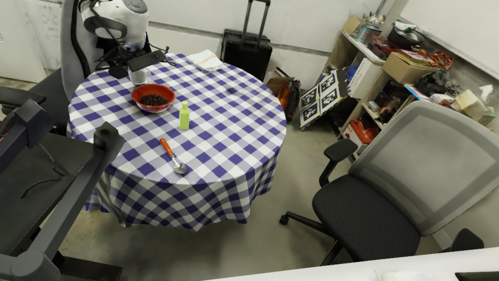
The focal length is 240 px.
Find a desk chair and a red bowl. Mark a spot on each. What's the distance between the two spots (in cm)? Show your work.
Desk chair: pixel (428, 158), depth ≈ 107.3 cm
Red bowl: pixel (164, 92), depth ≈ 102.7 cm
Difference across the image ≈ 121.1 cm
Depth difference = 107.3 - 102.7 = 4.6 cm
Distance = √(difference across the image² + depth difference²) = √(121.1² + 4.6²) = 121.2 cm
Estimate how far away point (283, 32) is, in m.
2.247
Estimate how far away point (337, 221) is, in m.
1.115
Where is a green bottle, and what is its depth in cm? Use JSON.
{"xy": [185, 111], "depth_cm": 88.2}
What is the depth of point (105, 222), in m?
1.334
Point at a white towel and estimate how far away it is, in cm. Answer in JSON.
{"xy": [212, 65], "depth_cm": 130.9}
